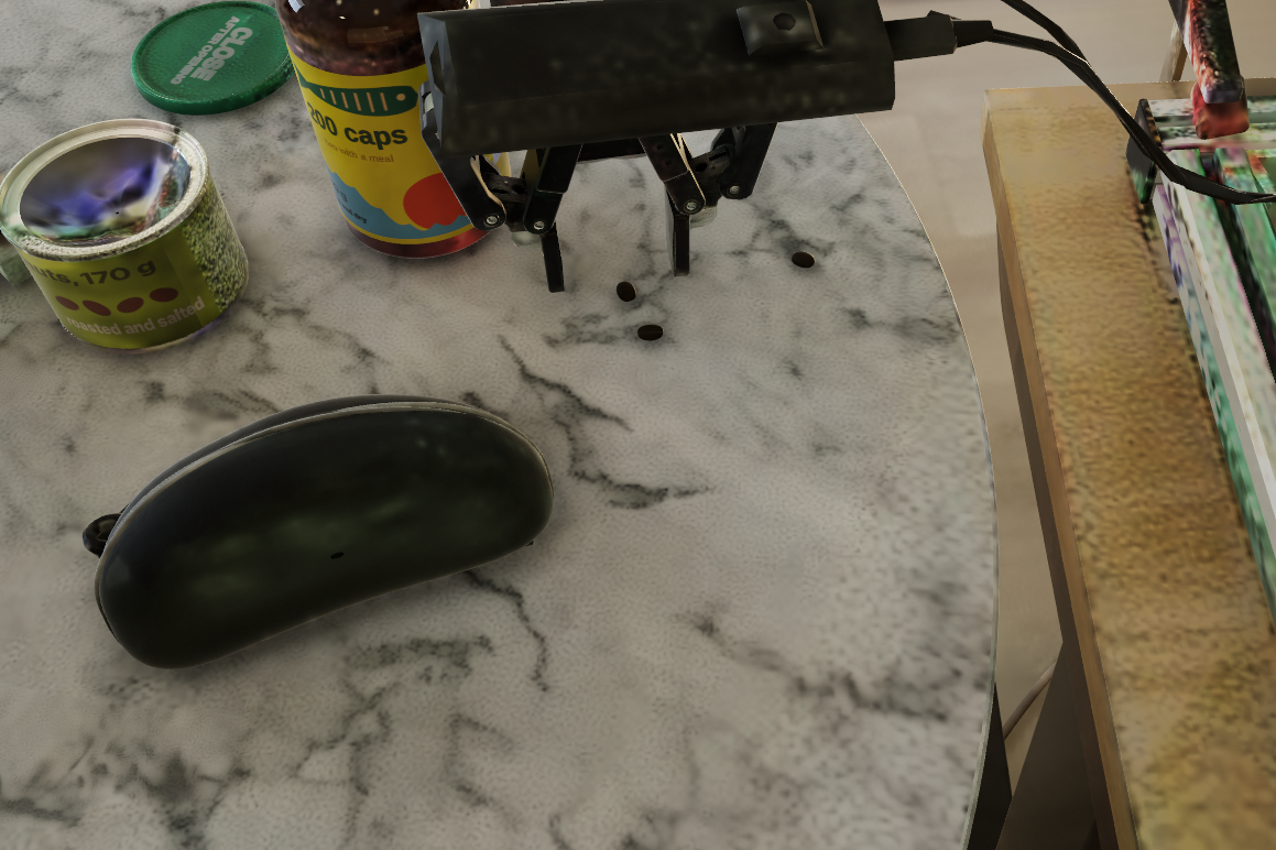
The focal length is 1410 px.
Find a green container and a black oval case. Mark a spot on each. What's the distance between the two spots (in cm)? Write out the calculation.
Green container: pixel (153, 291), depth ≈ 58.5 cm
Black oval case: pixel (222, 533), depth ≈ 46.9 cm
Difference across the image ≈ 11.4 cm
Depth difference = 58.5 - 46.9 = 11.6 cm
Total distance = √(difference across the image² + depth difference²) = √(11.4² + 11.6²) = 16.3 cm
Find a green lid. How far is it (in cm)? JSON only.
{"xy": [196, 43], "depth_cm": 73.4}
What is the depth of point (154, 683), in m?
0.510
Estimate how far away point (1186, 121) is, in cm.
67.6
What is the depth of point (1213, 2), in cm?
67.7
